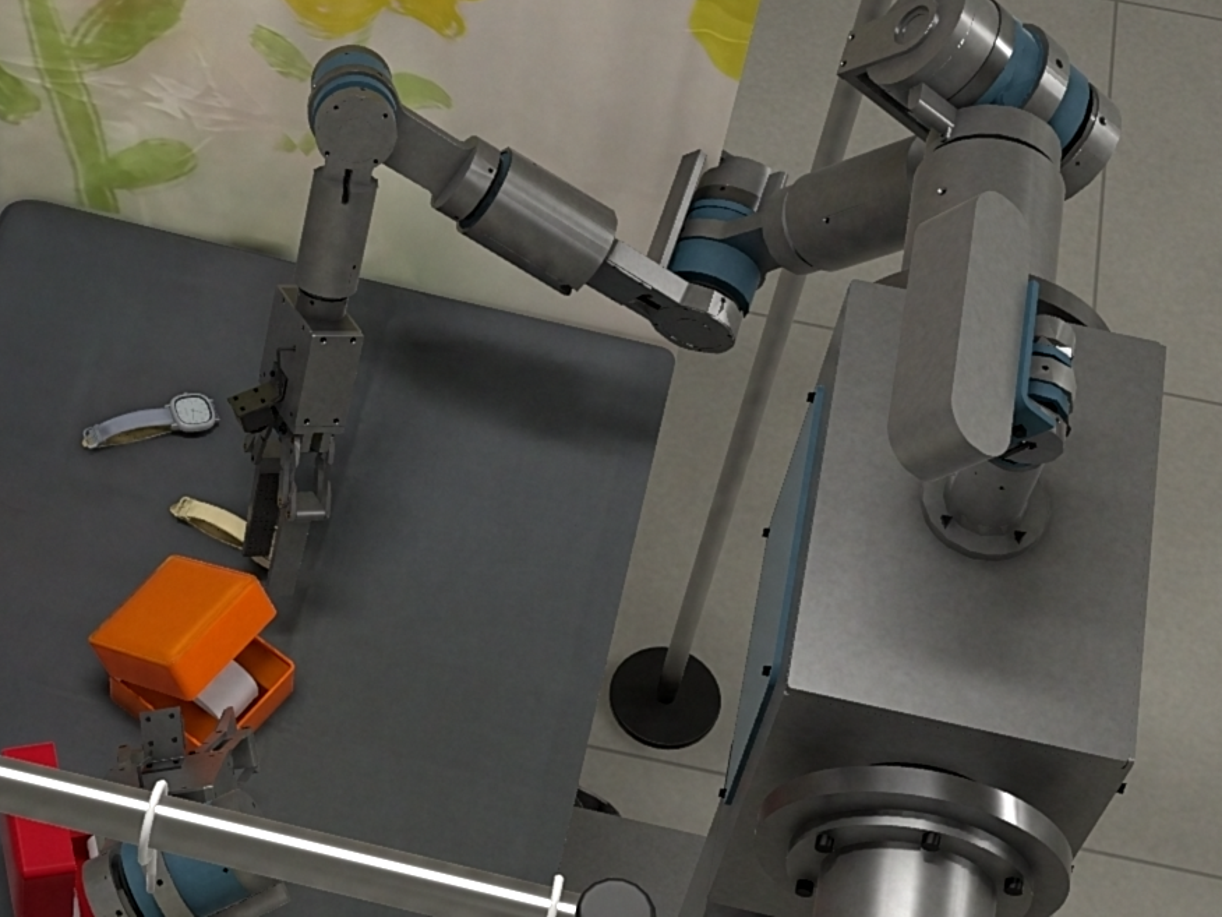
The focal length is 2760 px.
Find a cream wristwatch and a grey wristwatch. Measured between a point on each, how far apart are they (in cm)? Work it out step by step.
Cream wristwatch: pixel (211, 518), depth ~ 215.3 cm
Grey wristwatch: pixel (204, 416), depth ~ 221.4 cm
Gap across the image ~ 8.0 cm
Depth gap = 221.4 - 215.3 = 6.1 cm
Total distance = sqrt(gap across the image**2 + depth gap**2) = sqrt(8.0**2 + 6.1**2) = 10.1 cm
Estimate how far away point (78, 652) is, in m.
2.108
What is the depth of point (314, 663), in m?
2.112
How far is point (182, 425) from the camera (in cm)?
220.5
